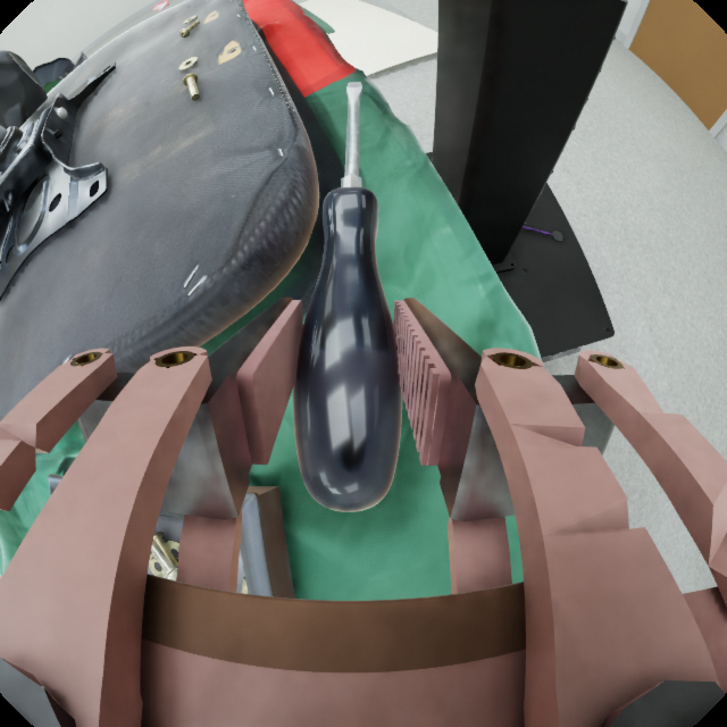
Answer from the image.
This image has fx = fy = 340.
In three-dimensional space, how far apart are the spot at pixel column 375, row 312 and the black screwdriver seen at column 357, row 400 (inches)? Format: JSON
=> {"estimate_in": 1.0}
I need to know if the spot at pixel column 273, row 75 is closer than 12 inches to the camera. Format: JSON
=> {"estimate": true}
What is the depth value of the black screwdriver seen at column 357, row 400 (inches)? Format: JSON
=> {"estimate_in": 3.4}
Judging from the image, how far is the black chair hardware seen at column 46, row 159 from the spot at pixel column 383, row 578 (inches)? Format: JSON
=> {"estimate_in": 15.2}
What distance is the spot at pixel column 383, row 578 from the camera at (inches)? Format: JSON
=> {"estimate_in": 5.9}
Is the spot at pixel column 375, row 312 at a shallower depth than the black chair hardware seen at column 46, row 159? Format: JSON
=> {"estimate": true}
